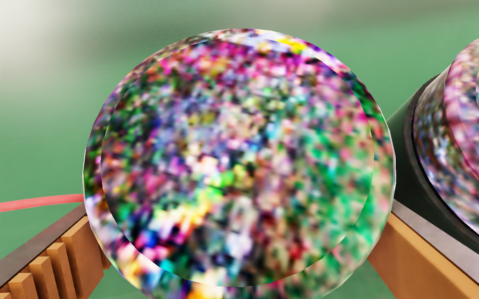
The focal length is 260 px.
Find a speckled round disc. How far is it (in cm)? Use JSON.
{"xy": [266, 169], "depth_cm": 5.6}
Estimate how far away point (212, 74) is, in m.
0.068
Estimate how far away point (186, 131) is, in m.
0.061
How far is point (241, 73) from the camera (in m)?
0.067
